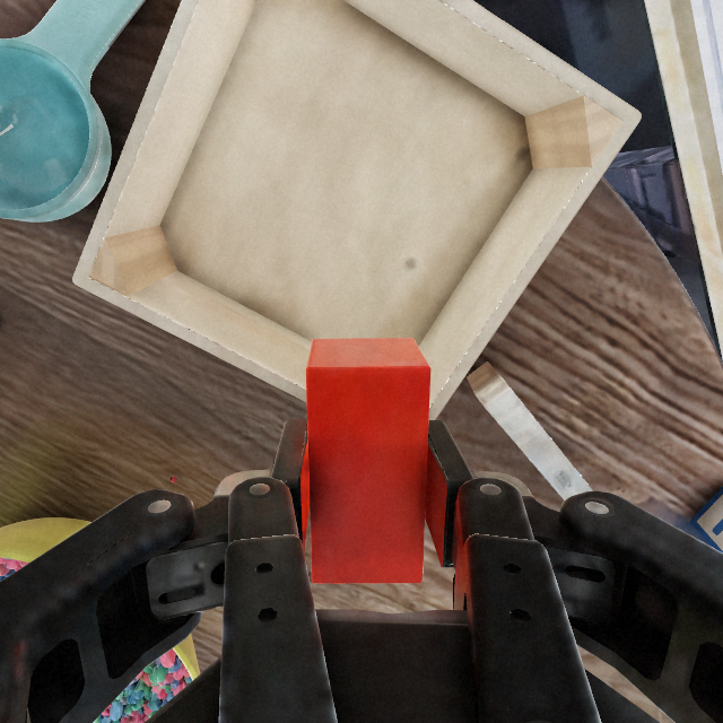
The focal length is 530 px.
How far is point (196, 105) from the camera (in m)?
0.189
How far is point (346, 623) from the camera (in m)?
0.074
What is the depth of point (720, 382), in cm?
24.9
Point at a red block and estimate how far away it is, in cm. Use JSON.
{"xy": [343, 399], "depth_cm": 12.4}
